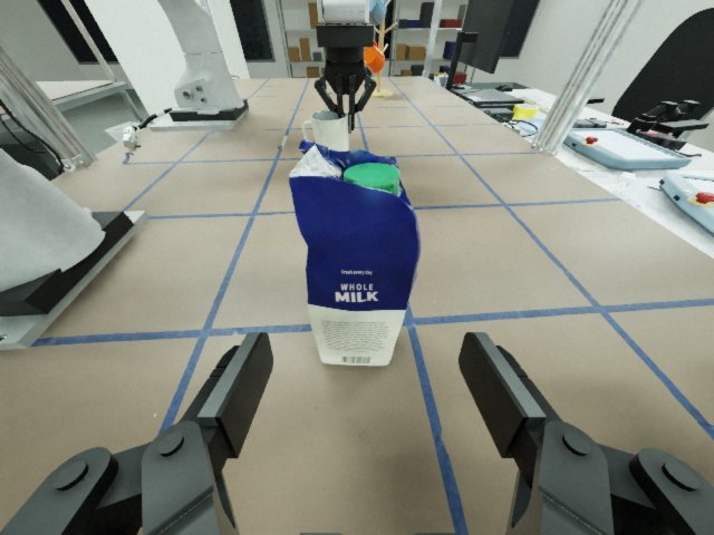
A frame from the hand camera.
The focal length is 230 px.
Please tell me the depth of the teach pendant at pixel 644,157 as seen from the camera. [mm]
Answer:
699
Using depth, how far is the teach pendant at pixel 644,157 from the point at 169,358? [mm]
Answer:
1237
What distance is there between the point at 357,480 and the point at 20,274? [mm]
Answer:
417
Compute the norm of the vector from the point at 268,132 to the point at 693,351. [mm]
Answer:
968
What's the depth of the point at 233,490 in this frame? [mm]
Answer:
178
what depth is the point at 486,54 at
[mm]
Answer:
1119
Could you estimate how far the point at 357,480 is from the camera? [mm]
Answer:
182
